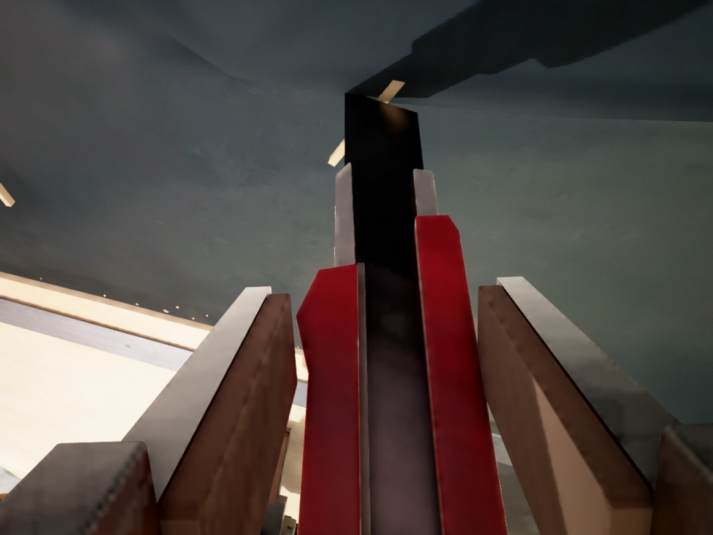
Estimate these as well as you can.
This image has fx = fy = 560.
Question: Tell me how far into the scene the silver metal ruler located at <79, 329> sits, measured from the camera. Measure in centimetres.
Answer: 27.5

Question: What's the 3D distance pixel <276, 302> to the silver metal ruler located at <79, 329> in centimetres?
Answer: 23.5

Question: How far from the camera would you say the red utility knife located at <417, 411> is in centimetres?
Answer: 8.3

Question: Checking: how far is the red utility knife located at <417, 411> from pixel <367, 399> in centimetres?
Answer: 0.8

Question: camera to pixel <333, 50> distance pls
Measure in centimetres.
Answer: 11.8

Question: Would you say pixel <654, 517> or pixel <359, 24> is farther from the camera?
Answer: pixel <359, 24>

